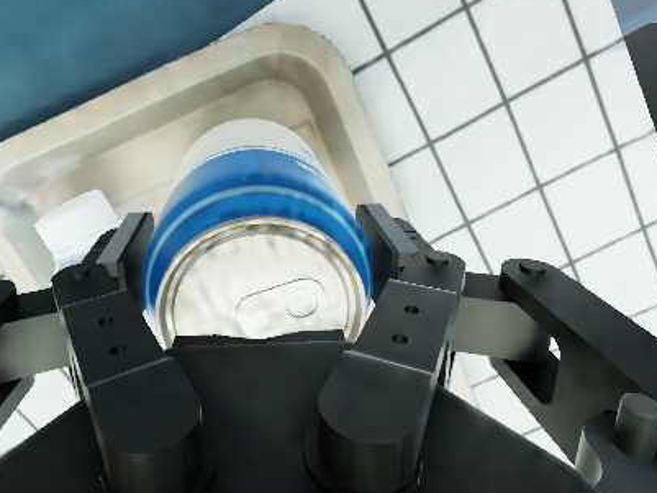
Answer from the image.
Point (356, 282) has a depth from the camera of 12.3 cm.
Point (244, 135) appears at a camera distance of 16.8 cm.
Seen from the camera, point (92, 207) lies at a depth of 18.5 cm.
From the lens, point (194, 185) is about 12.8 cm away.
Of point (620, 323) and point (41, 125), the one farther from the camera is point (41, 125).
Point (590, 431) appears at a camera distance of 8.3 cm.
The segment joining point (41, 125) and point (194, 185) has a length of 11.0 cm.
